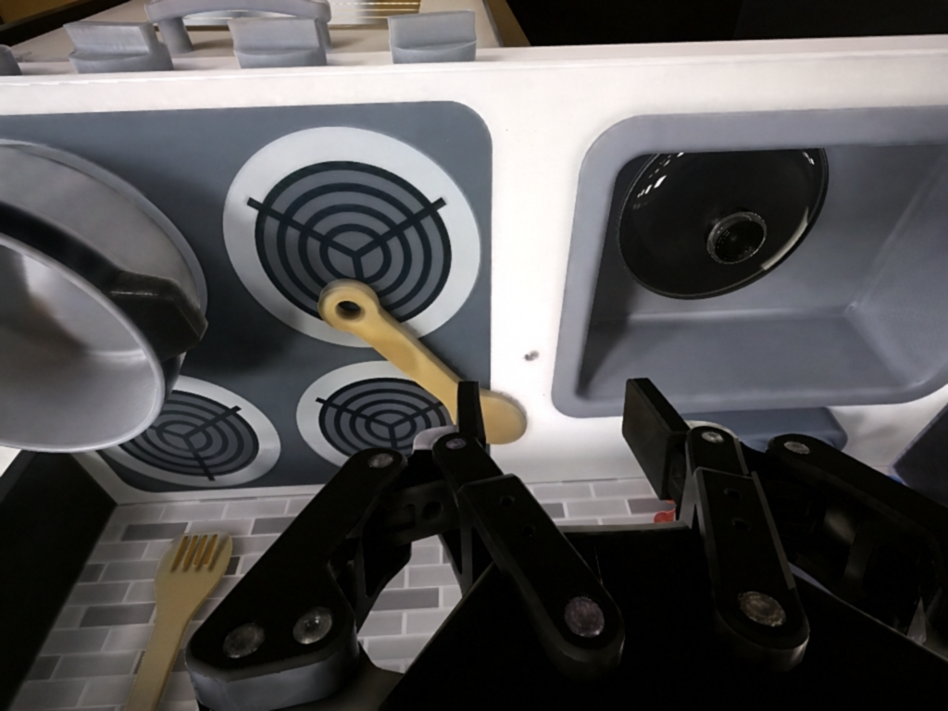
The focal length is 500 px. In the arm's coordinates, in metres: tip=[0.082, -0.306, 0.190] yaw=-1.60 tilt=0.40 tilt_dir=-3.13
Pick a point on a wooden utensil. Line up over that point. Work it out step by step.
Wooden utensil: at (197, 565)
Going straight down, the gripper lands at: (518, 251)
Gap right in the image ≈ -0.204 m
Gap up in the image ≈ -0.197 m
Image right, in the arm's axes = (cos(yaw), sin(yaw)) = (cos(-1.60), sin(-1.60)) = (-0.029, -1.000)
Image up, in the arm's axes = (-sin(yaw), cos(yaw)) = (1.000, -0.029)
Move = gap right * image right + gap up * image up = -0.204 * (-0.029, -1.000) + (-0.197) * (1.000, -0.029) = (-0.191, 0.210) m
Target = tip + move = (0.082, -0.306) + (-0.191, 0.210) = (-0.109, -0.096) m
Distance to move = sqrt((-0.191)^2 + 0.210^2) = 0.284 m
Lined up before moving (within 0.02 m)? 0.284 >= 0.02, so no
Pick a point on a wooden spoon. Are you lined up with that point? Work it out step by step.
Wooden spoon: at (435, 377)
Going straight down, the gripper lands at: (518, 251)
Gap right in the image ≈ -0.044 m
Gap up in the image ≈ -0.075 m
Image right, in the arm's axes = (cos(yaw), sin(yaw)) = (cos(-1.60), sin(-1.60)) = (-0.029, -1.000)
Image up, in the arm's axes = (-sin(yaw), cos(yaw)) = (1.000, -0.029)
Move = gap right * image right + gap up * image up = -0.044 * (-0.029, -1.000) + (-0.075) * (1.000, -0.029) = (-0.074, 0.046) m
Target = tip + move = (0.082, -0.306) + (-0.074, 0.046) = (0.008, -0.260) m
Distance to move = sqrt((-0.074)^2 + 0.046^2) = 0.087 m
Lined up (within 0.02 m)? 0.087 >= 0.02, so no
